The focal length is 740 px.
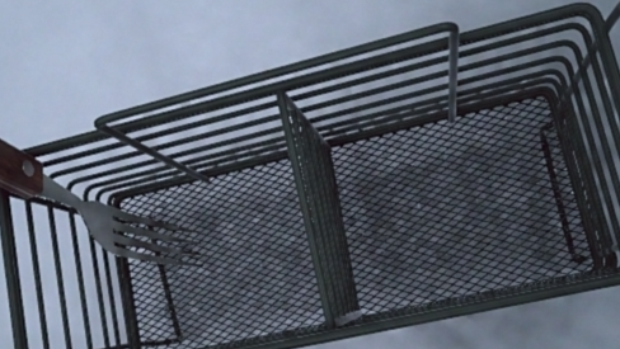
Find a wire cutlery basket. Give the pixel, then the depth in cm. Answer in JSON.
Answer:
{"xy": [322, 188], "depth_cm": 28.3}

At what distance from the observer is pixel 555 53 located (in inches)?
13.92

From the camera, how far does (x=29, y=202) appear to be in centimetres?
26.6

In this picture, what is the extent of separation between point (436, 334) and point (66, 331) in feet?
0.55

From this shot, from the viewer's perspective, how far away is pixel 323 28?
14.74 inches

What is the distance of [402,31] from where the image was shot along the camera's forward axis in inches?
14.46

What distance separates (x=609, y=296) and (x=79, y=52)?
0.29 m

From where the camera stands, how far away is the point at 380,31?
369 mm

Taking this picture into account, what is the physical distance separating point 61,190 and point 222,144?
6.5 cm

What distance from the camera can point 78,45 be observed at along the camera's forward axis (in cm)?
39.6

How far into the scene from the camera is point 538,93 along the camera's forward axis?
1.051 feet

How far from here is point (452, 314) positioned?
217 millimetres

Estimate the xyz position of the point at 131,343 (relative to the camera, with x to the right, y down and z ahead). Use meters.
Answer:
(-0.080, 0.076, 0.322)

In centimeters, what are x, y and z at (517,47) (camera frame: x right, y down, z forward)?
(9.7, -5.9, 35.7)
